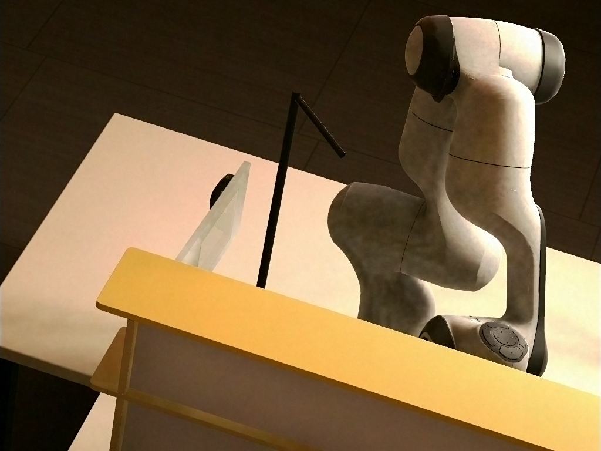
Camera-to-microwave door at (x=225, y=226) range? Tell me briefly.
Close to 10.5 feet.
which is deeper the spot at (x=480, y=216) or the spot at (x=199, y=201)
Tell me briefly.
I'd go with the spot at (x=199, y=201).
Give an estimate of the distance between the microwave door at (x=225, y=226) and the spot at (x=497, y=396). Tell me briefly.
About 1.6 feet apart.
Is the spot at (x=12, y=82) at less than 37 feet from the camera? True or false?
true
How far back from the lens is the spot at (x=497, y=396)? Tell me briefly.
9.6 feet or so.
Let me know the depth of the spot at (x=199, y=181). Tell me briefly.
Its depth is about 13.1 feet.
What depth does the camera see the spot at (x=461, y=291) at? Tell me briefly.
Roughly 12.7 feet from the viewpoint.
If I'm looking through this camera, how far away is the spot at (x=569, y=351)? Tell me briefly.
Looks like 12.5 feet.
